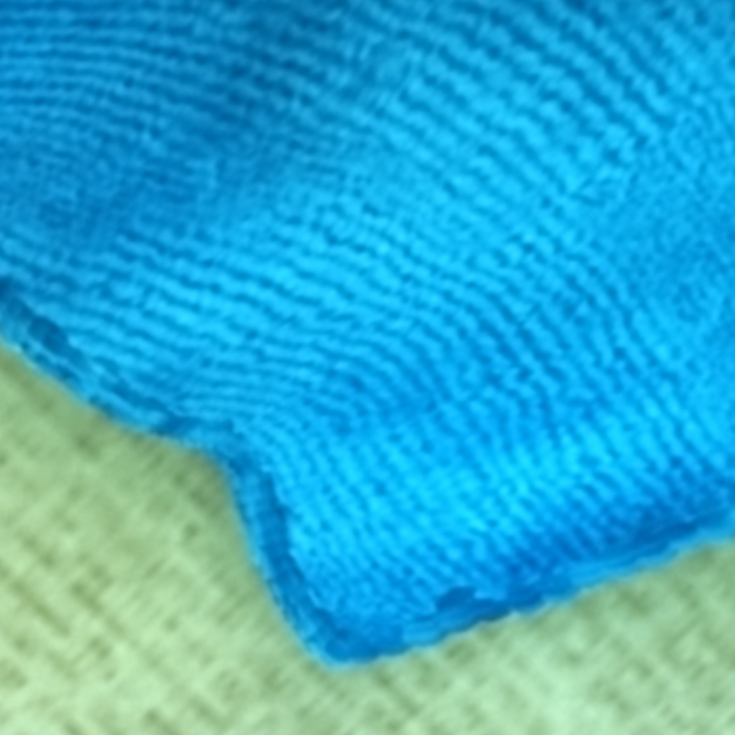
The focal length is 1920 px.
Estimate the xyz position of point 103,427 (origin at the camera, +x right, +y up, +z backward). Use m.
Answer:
(-0.024, -0.005, -0.178)

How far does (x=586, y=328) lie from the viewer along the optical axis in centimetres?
16.6

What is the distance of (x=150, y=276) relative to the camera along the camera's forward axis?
150 mm

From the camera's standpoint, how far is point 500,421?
0.561 feet

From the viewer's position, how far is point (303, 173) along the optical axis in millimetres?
147

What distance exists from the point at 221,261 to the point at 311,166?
10mm

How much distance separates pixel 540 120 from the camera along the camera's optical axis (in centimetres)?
14.8

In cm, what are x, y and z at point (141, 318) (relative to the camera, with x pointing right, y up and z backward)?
(-1.8, 0.4, -15.1)

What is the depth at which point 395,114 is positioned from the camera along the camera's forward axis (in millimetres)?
145

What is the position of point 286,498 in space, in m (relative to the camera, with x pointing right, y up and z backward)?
(-0.007, -0.012, -0.173)

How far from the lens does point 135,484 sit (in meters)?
0.179

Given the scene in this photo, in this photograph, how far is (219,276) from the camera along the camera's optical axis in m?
0.150

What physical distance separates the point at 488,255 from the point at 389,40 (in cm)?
2.2

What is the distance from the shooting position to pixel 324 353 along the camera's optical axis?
0.525ft
